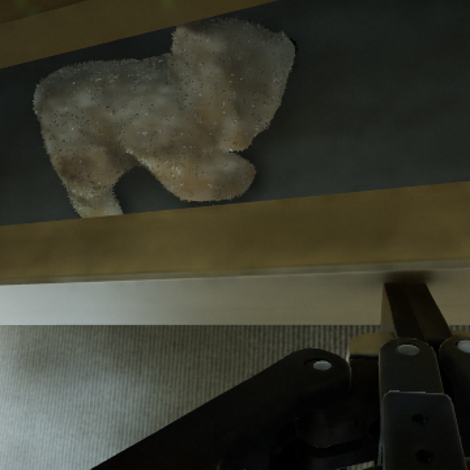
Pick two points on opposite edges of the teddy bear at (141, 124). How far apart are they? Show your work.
True span ≈ 15.1 cm
Opposite edges: (43, 146), (283, 94)
Span in pixels = √((283 - 43)² + (146 - 94)²) = 246 px
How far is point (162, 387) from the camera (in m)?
0.744
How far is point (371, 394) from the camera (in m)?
0.117
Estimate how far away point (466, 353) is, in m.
0.121
